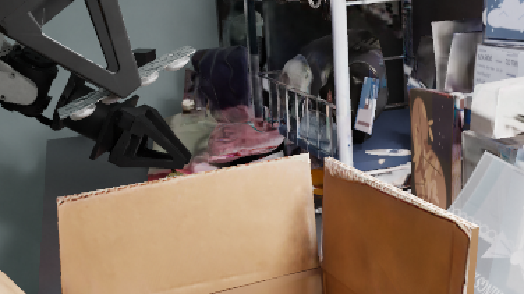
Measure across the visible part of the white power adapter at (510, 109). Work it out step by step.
Real size ≈ 4.7 cm
Edge pixels: (510, 79), (510, 136)
Apparent size = 136 − 79 = 57 px
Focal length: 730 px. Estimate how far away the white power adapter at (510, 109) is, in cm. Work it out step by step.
Depth = focal length × real size ÷ apparent size = 730 × 4.7 ÷ 57 = 60.2 cm
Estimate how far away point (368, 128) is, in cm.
78.3
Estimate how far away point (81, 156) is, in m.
1.288
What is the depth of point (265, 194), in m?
0.414
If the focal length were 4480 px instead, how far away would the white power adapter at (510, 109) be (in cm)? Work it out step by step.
Depth = focal length × real size ÷ apparent size = 4480 × 4.7 ÷ 57 = 369.4 cm
